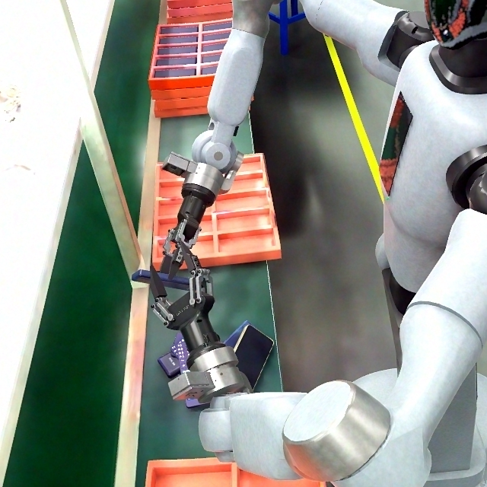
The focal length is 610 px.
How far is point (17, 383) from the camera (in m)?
0.74
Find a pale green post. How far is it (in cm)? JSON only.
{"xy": [98, 149], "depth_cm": 117.5}
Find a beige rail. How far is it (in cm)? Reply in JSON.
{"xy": [132, 427], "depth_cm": 118.1}
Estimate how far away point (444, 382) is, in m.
0.59
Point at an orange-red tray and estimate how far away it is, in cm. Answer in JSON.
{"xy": [196, 91], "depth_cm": 190.9}
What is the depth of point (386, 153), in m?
0.96
